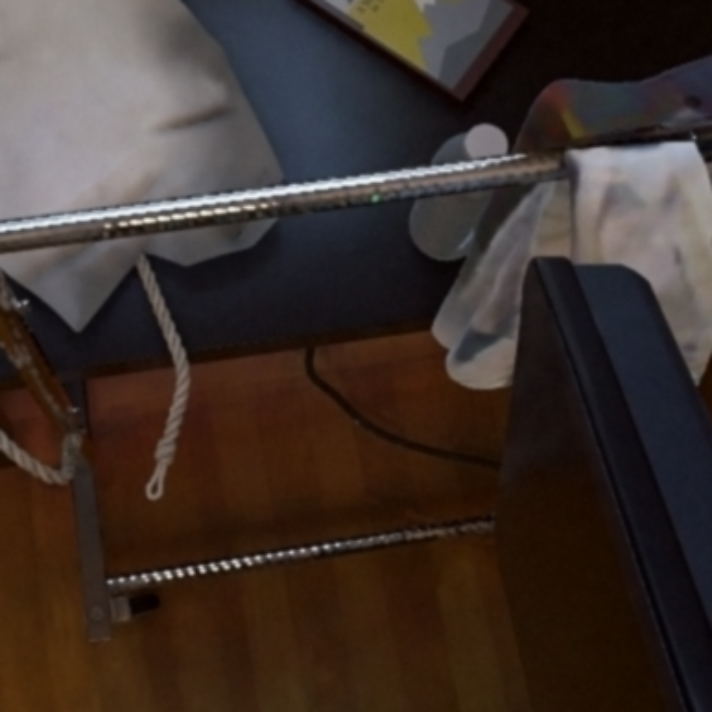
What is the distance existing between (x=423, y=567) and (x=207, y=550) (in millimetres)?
237

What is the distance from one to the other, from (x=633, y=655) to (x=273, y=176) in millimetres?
1093

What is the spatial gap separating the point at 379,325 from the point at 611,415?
107.8 centimetres

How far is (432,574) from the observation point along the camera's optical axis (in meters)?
1.55

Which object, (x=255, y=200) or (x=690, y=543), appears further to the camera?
(x=255, y=200)

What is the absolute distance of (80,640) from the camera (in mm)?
1504

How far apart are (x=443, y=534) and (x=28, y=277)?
563mm

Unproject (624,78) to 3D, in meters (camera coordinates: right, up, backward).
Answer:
(0.232, 0.241, -1.208)

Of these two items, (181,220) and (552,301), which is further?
(181,220)

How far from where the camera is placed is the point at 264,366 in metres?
1.59

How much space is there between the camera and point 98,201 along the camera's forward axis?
3.589 ft

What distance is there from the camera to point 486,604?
1554mm

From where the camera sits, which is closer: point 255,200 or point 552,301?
point 552,301

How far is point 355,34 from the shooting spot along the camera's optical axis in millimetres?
1180

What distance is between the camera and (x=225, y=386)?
157.7 cm

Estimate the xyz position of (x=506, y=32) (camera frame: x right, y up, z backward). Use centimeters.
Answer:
(12.9, 27.8, -118.5)

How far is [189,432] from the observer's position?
1.56 m
